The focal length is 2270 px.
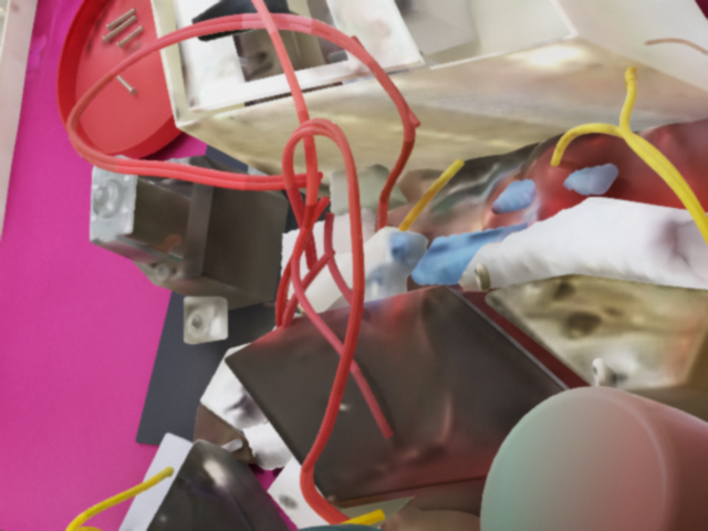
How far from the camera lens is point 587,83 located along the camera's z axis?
833 mm

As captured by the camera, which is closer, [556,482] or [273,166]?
[556,482]

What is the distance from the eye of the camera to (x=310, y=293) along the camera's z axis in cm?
89.9

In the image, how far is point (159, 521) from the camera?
0.948 metres

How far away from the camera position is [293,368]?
0.872 metres

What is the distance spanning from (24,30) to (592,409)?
1.803 ft

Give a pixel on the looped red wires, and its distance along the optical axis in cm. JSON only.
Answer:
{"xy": [246, 179], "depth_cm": 87.4}

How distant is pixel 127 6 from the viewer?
1.109m

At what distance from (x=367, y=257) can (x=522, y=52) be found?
0.107 meters

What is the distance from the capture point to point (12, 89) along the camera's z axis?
45.14 inches

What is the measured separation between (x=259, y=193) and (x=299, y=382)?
0.137m

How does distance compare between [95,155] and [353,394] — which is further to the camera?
[95,155]

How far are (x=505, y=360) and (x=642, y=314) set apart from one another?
0.055m

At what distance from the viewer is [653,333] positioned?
2.524ft

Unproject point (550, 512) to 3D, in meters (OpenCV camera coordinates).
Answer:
(0.060, 0.075, 0.690)

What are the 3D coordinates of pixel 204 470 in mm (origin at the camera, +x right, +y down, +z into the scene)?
(-62, 85, 940)

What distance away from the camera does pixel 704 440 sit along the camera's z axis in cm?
68.9

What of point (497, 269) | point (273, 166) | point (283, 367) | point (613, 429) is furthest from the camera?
point (273, 166)
